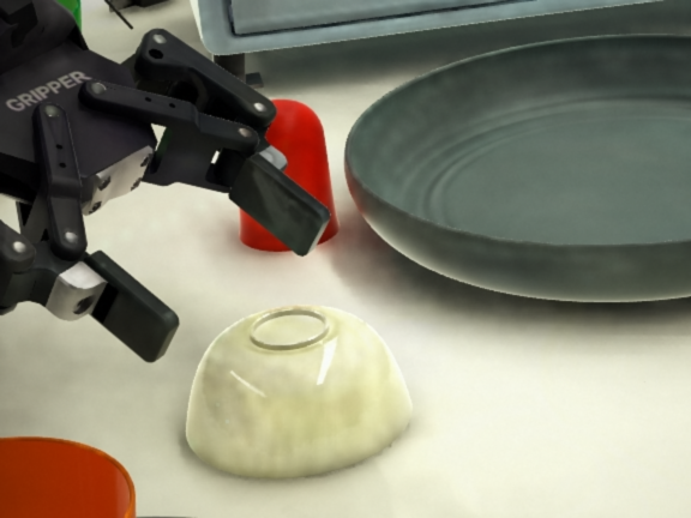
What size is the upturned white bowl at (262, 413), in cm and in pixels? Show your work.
Real size ≈ 7.6 cm
Opposite edges: (188, 409), (401, 373)
Apparent size = √((401 − 188)² + (409 − 373)²) = 216 px
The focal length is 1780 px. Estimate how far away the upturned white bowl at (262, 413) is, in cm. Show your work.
Distance from the camera = focal length × real size ÷ apparent size = 1780 × 7.6 ÷ 216 = 62.6 cm
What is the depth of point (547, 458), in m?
0.612
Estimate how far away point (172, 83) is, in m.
0.684
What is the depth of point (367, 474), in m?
0.610
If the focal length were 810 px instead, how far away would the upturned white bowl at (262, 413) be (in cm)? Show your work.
Distance from the camera = focal length × real size ÷ apparent size = 810 × 7.6 ÷ 216 = 28.5 cm
